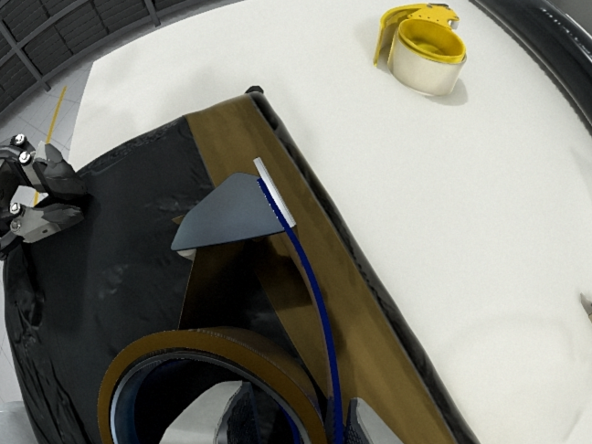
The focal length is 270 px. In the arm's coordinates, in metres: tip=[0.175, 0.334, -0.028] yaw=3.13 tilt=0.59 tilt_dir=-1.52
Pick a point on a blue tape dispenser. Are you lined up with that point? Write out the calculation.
Blue tape dispenser: at (204, 302)
Spot straight below the gripper: (303, 391)
Gap right in the picture ≈ -0.040 m
Gap up in the picture ≈ 0.042 m
Picture right, in the arm's axes = (cos(yaw), sin(yaw)) = (cos(3.13), sin(3.13)) = (-1.000, 0.012)
Picture up, in the arm's axes = (-sin(yaw), cos(yaw)) = (-0.012, -1.000)
Move = gap right × picture right + gap up × picture up = -0.040 × (-1.000, 0.012) + 0.042 × (-0.012, -1.000) = (0.039, -0.042) m
New position = tip + move = (0.175, 0.334) + (0.039, -0.042) = (0.214, 0.292) m
Length of the move = √(0.039² + (-0.042)²) = 0.057 m
Lined up (within 0.02 m)? 0.057 ≥ 0.02, so no
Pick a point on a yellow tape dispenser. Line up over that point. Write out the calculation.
Yellow tape dispenser: at (419, 31)
Spot straight below the gripper: (303, 391)
Gap right in the picture ≈ 0.134 m
Gap up in the picture ≈ 0.326 m
Picture right, in the arm's axes = (cos(yaw), sin(yaw)) = (cos(3.13), sin(3.13)) = (-1.000, 0.012)
Picture up, in the arm's axes = (-sin(yaw), cos(yaw)) = (-0.012, -1.000)
Move = gap right × picture right + gap up × picture up = 0.134 × (-1.000, 0.012) + 0.326 × (-0.012, -1.000) = (-0.138, -0.324) m
New position = tip + move = (0.175, 0.334) + (-0.138, -0.324) = (0.037, 0.010) m
Length of the move = √((-0.138)² + (-0.324)²) = 0.352 m
Lined up already (within 0.02 m)? 0.352 ≥ 0.02, so no
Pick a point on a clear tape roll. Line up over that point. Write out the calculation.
Clear tape roll: at (402, 58)
Spot straight below the gripper: (303, 391)
Gap right in the picture ≈ 0.101 m
Gap up in the picture ≈ 0.274 m
Picture right, in the arm's axes = (cos(yaw), sin(yaw)) = (cos(3.13), sin(3.13)) = (-1.000, 0.012)
Picture up, in the arm's axes = (-sin(yaw), cos(yaw)) = (-0.012, -1.000)
Move = gap right × picture right + gap up × picture up = 0.101 × (-1.000, 0.012) + 0.274 × (-0.012, -1.000) = (-0.104, -0.273) m
New position = tip + move = (0.175, 0.334) + (-0.104, -0.273) = (0.071, 0.061) m
Length of the move = √((-0.104)² + (-0.273)²) = 0.292 m
Lined up already (within 0.02 m)? 0.292 ≥ 0.02, so no
